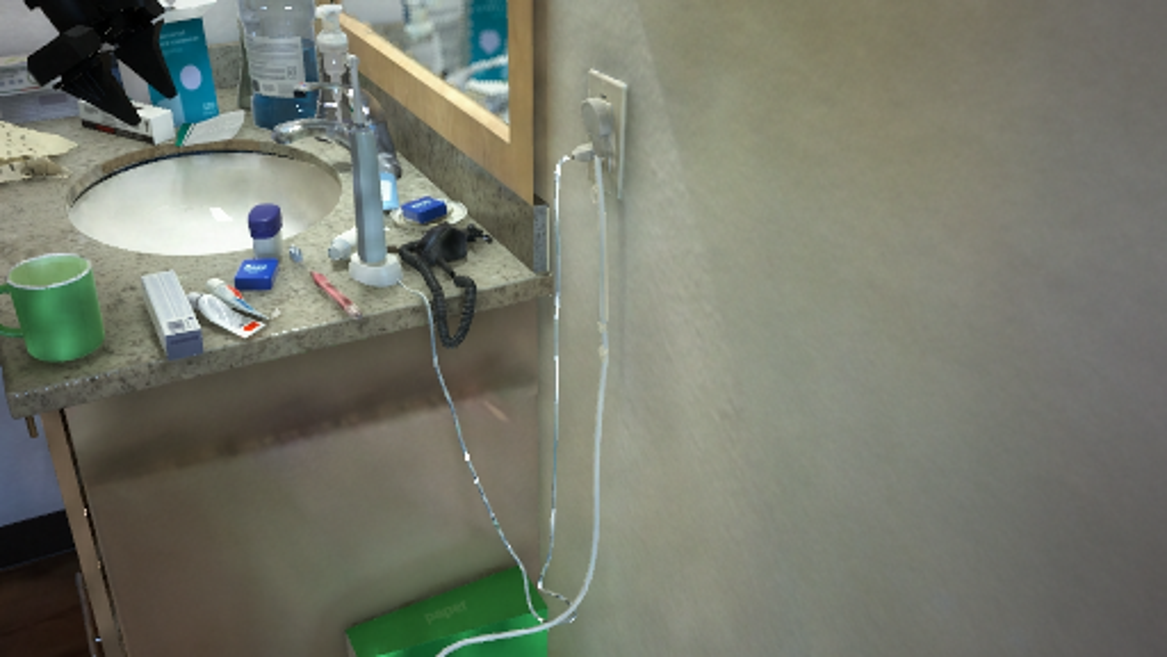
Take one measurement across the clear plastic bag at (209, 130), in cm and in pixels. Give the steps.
Real size ≈ 10.0 cm
Edges: (178, 138), (243, 122)
Size in the image = √((243 - 178)² + (138 - 122)²) = 67 px
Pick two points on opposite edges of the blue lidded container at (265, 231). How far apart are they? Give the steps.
Real size ≈ 6.3 cm
Edges: (265, 203), (265, 257)
Size in the image = 257 - 203 = 54 px
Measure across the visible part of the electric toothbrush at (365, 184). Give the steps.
Real size ≈ 15.5 cm
Edges: (360, 123), (373, 261)
Size in the image = √((373 - 360)² + (261 - 123)²) = 139 px
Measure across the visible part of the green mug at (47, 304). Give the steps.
Real size ≈ 10.9 cm
Edges: (39, 255), (57, 362)
Size in the image = √((57 - 39)² + (362 - 255)²) = 109 px
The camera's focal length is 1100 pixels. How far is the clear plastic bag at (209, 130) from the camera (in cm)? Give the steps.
Depth = focal length · real size / size in the image = 1100 · 10.0 / 67 = 164.2 cm
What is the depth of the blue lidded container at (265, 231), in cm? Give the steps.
Depth = focal length · real size / size in the image = 1100 · 6.3 / 54 = 128.3 cm
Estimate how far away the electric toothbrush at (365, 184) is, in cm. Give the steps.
Depth = focal length · real size / size in the image = 1100 · 15.5 / 139 = 122.7 cm
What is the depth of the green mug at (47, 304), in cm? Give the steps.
Depth = focal length · real size / size in the image = 1100 · 10.9 / 109 = 110.0 cm
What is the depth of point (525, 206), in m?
1.24
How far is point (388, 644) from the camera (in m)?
1.35
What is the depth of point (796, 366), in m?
0.88
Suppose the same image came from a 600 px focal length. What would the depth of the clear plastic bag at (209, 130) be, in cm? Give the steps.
Depth = focal length · real size / size in the image = 600 · 10.0 / 67 = 89.6 cm
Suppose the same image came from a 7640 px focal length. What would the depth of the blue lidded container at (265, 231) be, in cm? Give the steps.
Depth = focal length · real size / size in the image = 7640 · 6.3 / 54 = 891.3 cm
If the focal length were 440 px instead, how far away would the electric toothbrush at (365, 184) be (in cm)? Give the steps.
Depth = focal length · real size / size in the image = 440 · 15.5 / 139 = 49.1 cm
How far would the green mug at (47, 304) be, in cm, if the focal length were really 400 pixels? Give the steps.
Depth = focal length · real size / size in the image = 400 · 10.9 / 109 = 40.0 cm
